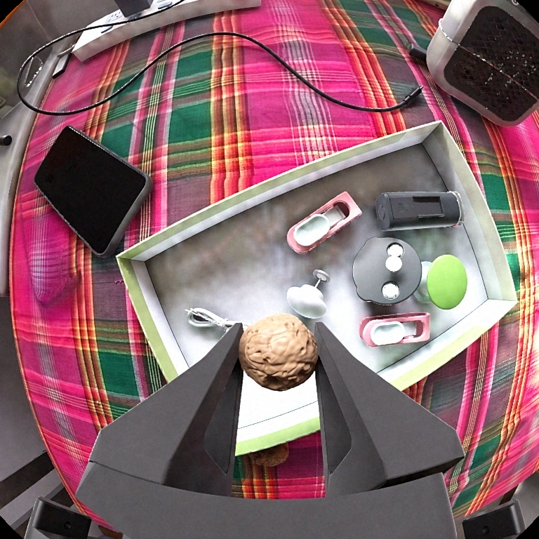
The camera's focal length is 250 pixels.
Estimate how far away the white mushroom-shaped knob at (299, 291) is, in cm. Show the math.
Actual size ≈ 2.1 cm
Opposite edges: (288, 290), (322, 294)
Size in the image = √((322 − 288)² + (294 − 290)²) = 34 px
Distance = focal length × actual size ÷ size in the image = 250 × 2.1 ÷ 34 = 15.4 cm
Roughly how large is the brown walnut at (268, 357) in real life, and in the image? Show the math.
Actual size ≈ 3.1 cm
Opposite edges: (243, 370), (313, 335)
Size in the image = √((313 − 243)² + (370 − 335)²) = 78 px
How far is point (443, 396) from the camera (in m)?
0.160
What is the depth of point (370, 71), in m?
0.176
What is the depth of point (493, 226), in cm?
12.9
